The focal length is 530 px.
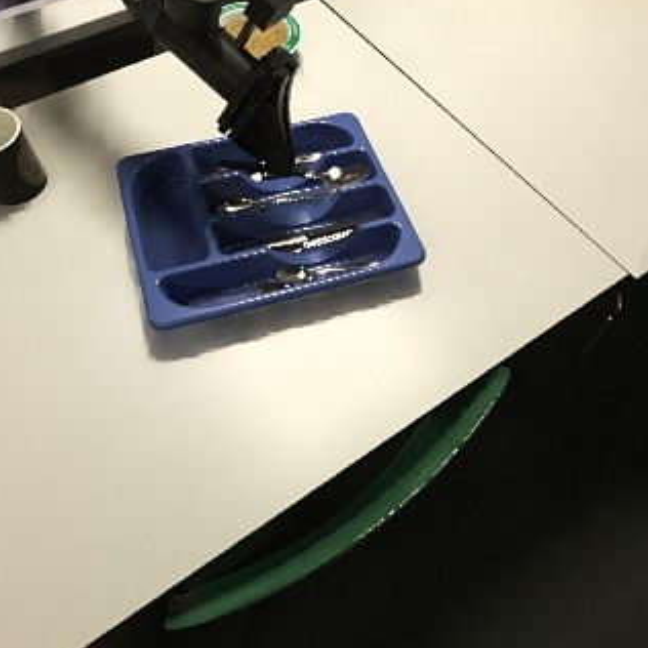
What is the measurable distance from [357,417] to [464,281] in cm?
24.1

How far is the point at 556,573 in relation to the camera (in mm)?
1195

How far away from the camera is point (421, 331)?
66.0 cm

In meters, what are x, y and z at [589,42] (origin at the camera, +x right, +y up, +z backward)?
(0.475, 0.501, -0.974)

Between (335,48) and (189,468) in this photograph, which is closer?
(189,468)

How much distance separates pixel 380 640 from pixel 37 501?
876 mm

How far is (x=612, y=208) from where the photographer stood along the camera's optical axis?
77.8 cm

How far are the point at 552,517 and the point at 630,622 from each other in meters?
0.262

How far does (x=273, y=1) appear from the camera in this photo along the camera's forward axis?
0.523m

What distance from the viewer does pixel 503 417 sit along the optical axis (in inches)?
54.55

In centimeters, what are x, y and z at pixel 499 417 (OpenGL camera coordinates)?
(46.5, -25.2, -138.5)

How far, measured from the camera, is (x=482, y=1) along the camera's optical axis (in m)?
1.025

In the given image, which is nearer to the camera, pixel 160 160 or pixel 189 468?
pixel 189 468

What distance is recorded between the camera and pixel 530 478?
130.5cm

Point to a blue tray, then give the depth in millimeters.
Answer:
[177,257], 700 millimeters

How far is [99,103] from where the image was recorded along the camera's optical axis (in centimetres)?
84.6

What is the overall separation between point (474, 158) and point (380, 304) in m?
0.307
